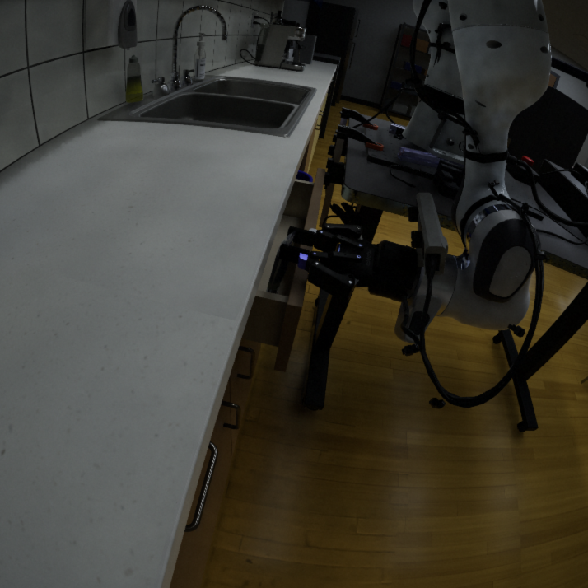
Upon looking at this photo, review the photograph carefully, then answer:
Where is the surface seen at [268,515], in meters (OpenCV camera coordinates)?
(-0.080, 0.699, 0.867)

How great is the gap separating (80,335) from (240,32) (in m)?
2.159

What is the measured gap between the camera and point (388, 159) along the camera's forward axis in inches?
24.01

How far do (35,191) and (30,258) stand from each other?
0.206 m

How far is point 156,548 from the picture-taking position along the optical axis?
0.159 metres

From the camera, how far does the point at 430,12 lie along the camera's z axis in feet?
1.490

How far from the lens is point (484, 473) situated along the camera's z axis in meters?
1.020

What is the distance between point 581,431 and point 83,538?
2061 mm

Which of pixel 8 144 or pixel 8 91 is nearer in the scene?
pixel 8 91

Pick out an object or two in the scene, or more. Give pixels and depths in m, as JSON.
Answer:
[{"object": "clear pump bottle", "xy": [201, 64], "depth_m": 1.098}, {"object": "espresso machine", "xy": [278, 49], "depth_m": 1.615}, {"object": "grey dispenser lever", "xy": [125, 32], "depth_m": 0.568}, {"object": "faucet spout", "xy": [183, 16], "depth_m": 0.797}]

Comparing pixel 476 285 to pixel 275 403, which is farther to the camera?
pixel 275 403

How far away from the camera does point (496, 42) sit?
0.649 feet

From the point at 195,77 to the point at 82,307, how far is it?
127.9cm

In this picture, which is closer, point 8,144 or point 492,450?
point 8,144

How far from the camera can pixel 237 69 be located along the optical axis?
1.522 metres

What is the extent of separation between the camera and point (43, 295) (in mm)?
285

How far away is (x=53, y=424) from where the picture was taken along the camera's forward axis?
7.88 inches

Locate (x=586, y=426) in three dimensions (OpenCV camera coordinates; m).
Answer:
(1.621, 0.744, 1.187)
